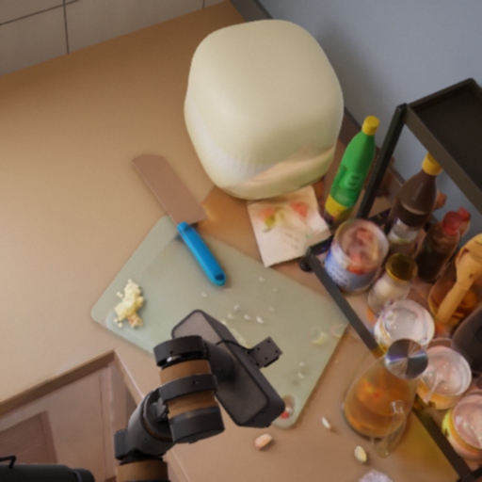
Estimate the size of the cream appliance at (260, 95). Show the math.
Actual size ≈ 29.5 cm
Endpoints: (242, 23), (285, 193)
Size in the image = √((285 − 242)² + (193 − 23)²) = 175 px
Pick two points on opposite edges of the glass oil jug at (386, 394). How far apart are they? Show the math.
Actual size ≈ 9.0 cm
Endpoints: (354, 383), (412, 404)
Size in the image = √((412 − 354)² + (404 − 383)²) = 62 px
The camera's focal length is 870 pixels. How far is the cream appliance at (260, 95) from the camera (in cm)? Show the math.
Distance = focal length × actual size ÷ size in the image = 870 × 29.5 ÷ 175 = 146.7 cm
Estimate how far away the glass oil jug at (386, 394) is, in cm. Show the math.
Distance = focal length × actual size ÷ size in the image = 870 × 9.0 ÷ 62 = 126.3 cm
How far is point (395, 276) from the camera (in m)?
1.307
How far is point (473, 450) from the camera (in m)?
1.244
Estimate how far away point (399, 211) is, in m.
1.329
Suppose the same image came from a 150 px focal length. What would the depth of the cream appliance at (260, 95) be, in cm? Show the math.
Distance = focal length × actual size ÷ size in the image = 150 × 29.5 ÷ 175 = 25.3 cm
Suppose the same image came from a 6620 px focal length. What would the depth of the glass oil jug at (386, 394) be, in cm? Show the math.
Distance = focal length × actual size ÷ size in the image = 6620 × 9.0 ÷ 62 = 961.0 cm
